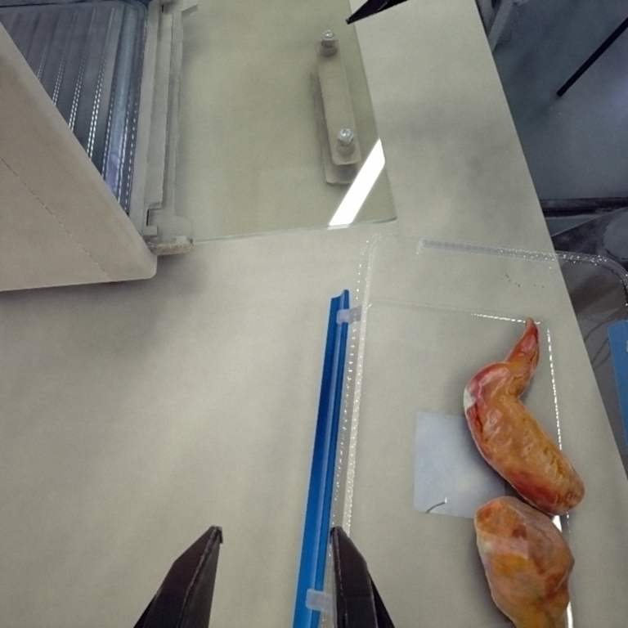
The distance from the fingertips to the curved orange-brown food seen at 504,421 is 5.3 in.
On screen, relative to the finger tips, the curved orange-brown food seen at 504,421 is higher.
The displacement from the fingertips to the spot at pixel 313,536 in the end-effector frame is 0.3 in to the right, 2.0 in down and 1.7 in forward.
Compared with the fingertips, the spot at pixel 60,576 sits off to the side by 4.4 in to the left.
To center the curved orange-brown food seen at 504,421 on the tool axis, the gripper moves 4.0 in to the right and 0.9 in down.
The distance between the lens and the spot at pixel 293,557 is 8.0 in.
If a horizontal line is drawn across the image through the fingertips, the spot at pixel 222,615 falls below it.
